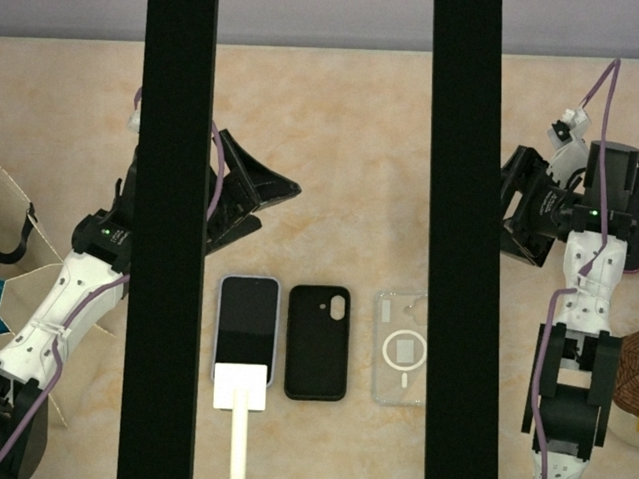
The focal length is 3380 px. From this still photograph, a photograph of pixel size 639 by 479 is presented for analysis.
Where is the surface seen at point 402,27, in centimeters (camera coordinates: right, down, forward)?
(10.5, -27.1, 430.3)

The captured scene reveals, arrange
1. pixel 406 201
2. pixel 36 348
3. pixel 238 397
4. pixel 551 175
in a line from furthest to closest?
pixel 406 201 → pixel 551 175 → pixel 36 348 → pixel 238 397

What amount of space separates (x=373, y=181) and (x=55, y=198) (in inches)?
15.60

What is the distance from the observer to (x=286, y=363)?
160.47 inches

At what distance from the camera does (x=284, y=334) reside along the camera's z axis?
4.108 metres

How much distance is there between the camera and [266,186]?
3.809 metres

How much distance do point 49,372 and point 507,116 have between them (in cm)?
89.4

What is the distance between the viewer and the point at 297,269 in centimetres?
415.0

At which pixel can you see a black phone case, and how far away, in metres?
[309,378], 4.077 metres

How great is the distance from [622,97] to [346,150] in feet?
1.171

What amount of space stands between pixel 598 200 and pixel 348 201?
45.9 centimetres

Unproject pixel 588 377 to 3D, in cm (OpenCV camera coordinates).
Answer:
(32.5, 16.7, 408.3)

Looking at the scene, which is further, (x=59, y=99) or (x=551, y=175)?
(x=59, y=99)

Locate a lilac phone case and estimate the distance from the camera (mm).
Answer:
(269, 387), 4065 mm

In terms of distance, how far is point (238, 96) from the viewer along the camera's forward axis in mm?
4262

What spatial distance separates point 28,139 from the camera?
166.62 inches

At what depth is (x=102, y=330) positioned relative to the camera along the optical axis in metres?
4.087

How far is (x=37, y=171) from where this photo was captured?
4211mm

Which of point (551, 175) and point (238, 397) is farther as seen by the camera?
point (551, 175)
